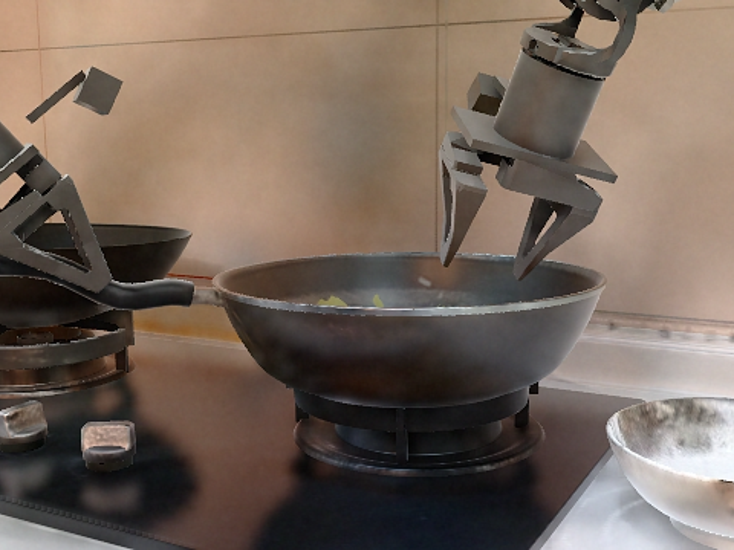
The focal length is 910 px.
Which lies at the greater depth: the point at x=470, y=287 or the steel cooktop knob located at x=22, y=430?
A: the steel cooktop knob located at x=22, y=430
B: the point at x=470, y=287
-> B
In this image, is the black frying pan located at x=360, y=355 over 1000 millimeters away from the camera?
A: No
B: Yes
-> A
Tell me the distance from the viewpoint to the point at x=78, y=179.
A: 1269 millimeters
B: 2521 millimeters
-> A
